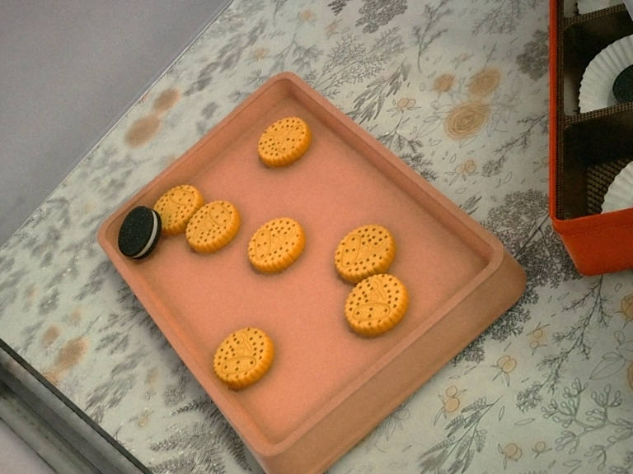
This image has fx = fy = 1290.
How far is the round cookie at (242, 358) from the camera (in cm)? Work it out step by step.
Real size ≈ 4.9 cm
Opposite edges: (221, 380), (266, 335)
Size in pixels = √((266 - 221)² + (380 - 335)²) = 64 px
Distance from the camera = focal length · real size / size in pixels = 1290 · 4.9 / 64 = 98.8 cm
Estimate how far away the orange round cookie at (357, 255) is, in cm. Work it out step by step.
Real size ≈ 4.9 cm
Opposite edges: (334, 264), (395, 241)
Size in pixels = √((395 - 334)² + (264 - 241)²) = 65 px
Distance from the camera = focal length · real size / size in pixels = 1290 · 4.9 / 65 = 97.2 cm
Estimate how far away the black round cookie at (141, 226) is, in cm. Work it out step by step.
Real size ≈ 4.6 cm
Opposite edges: (130, 257), (149, 208)
Size in pixels = √((149 - 130)² + (257 - 208)²) = 53 px
Distance from the camera = focal length · real size / size in pixels = 1290 · 4.6 / 53 = 112.0 cm
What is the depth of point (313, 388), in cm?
93.6
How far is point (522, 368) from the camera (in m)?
0.885
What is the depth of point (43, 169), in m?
1.292
